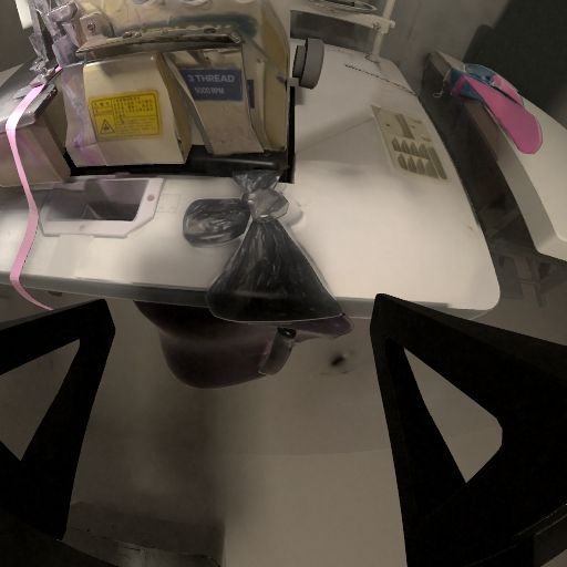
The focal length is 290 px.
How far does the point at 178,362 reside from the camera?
1.259ft

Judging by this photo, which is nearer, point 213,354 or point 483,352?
point 483,352

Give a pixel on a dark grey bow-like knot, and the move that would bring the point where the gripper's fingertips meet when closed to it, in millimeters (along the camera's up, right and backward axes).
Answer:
(257, 291), offset (4, -3, -132)

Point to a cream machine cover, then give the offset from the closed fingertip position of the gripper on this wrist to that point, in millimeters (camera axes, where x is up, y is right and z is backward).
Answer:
[110, 110], offset (156, -129, -95)

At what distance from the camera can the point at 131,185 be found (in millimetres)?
257

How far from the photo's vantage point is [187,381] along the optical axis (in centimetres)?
41.9

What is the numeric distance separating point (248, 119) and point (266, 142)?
42 mm

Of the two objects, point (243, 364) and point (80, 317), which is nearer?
point (80, 317)

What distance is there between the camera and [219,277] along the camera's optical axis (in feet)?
0.73

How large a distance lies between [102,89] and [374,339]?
0.857 feet

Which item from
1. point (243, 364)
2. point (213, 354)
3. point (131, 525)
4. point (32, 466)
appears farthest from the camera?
point (131, 525)

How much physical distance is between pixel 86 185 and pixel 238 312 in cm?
21.8

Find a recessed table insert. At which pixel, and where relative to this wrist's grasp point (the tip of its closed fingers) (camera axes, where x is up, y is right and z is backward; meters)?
[109,207], offset (0.093, -0.175, -0.184)

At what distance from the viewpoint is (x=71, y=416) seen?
6.4 centimetres

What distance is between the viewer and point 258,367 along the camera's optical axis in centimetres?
44.5

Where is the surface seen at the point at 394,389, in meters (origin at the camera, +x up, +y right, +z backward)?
(-0.027, 0.029, -0.068)

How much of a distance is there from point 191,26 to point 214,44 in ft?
0.08

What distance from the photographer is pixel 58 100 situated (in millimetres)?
188

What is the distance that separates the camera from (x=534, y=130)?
1.312 feet

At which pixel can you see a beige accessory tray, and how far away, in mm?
(401, 147), 339 mm

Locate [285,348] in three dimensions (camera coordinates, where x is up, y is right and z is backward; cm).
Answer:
(-7.3, 0.2, -32.5)
